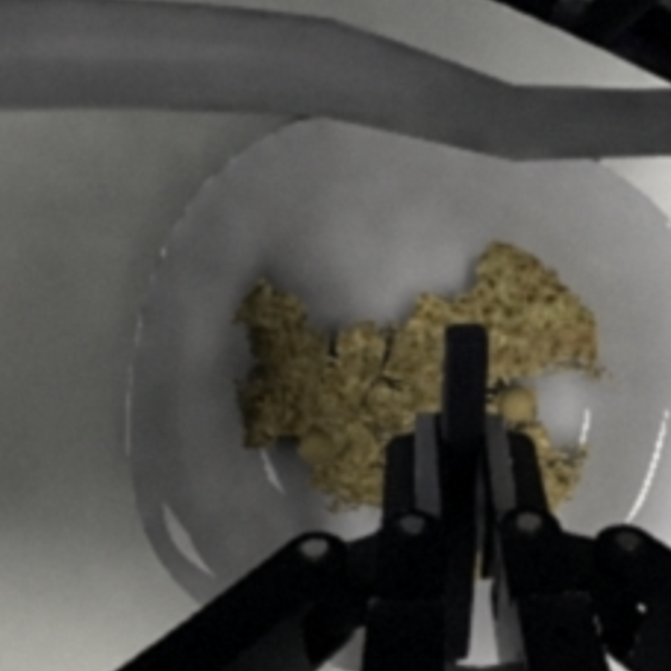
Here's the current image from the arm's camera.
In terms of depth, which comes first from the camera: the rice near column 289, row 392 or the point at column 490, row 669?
The point at column 490, row 669.

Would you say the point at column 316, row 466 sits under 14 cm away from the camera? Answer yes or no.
No.

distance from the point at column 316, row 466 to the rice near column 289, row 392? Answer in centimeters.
3.1 cm.

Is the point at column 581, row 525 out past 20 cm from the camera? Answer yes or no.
Yes.

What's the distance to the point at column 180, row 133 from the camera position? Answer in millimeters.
258 mm.

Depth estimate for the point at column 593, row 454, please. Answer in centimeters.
24.8 cm.

